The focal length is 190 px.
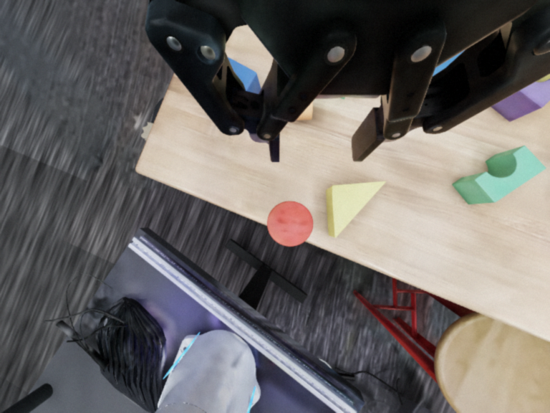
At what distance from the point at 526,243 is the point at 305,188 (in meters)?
0.321

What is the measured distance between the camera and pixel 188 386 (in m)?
0.279

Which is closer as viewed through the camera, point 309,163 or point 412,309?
point 309,163

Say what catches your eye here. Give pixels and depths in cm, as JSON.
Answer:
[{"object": "red cylinder", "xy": [283, 222], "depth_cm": 15.6}, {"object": "small green notched block", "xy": [523, 169], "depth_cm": 24.3}, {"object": "yellow triangular block", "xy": [359, 195], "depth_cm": 26.2}]

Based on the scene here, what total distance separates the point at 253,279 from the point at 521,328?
0.809m

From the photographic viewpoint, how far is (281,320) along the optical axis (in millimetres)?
1260

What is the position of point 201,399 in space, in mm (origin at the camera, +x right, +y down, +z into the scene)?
(-100, 263, 261)

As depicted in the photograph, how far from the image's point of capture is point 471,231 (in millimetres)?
280

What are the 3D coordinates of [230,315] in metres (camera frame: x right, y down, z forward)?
(-0.090, 0.221, 0.389)

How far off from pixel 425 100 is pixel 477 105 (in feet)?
0.074

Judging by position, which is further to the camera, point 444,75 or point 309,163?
point 309,163

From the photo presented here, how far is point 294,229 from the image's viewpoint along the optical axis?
0.155 metres

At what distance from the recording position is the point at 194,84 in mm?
74

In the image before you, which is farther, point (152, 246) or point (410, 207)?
point (152, 246)

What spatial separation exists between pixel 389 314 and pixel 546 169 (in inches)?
48.05

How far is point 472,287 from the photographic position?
27.6cm

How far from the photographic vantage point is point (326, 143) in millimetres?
309

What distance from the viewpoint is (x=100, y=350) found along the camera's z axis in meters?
0.416
